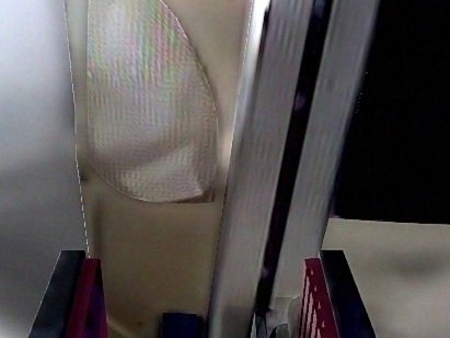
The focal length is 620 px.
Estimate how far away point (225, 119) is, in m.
0.421
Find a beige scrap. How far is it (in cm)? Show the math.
Position in the image: (151, 90)
Edges: (87, 84), (209, 84)
Size in the image = 209 - 87 = 122 px
Real size: about 7.9 cm
Distance from the camera = focal length * real size / size in the image = 620 * 7.9 / 122 = 40.1 cm
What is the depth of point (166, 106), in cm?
40.6
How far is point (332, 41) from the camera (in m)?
0.382
